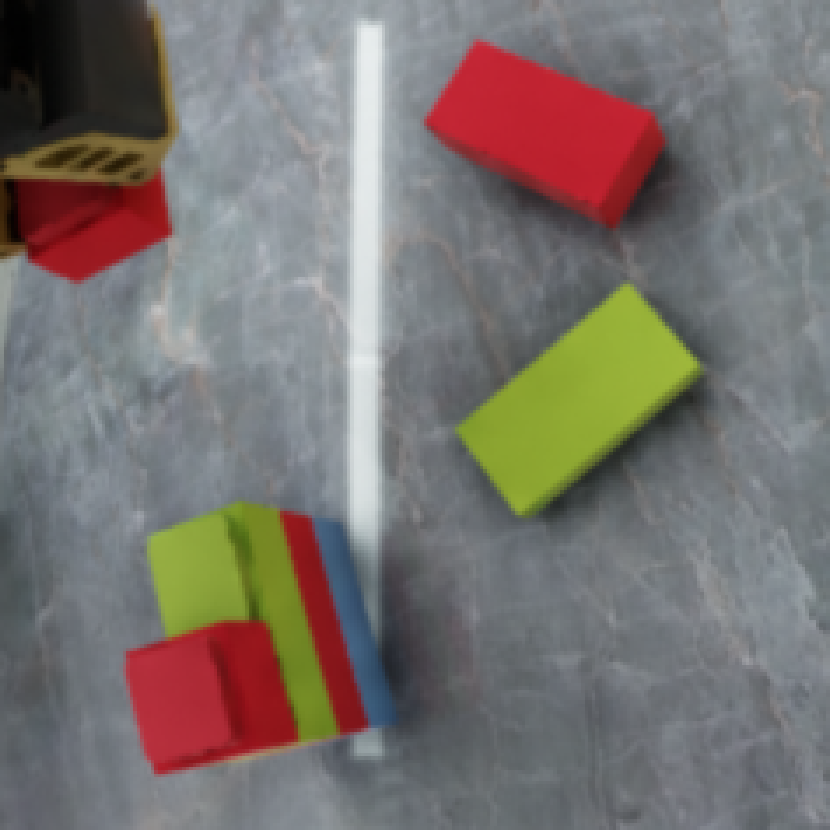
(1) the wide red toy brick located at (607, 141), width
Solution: Roughly 34 millimeters
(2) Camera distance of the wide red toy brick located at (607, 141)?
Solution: Roughly 290 millimeters
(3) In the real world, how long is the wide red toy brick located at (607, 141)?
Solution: Roughly 66 millimeters
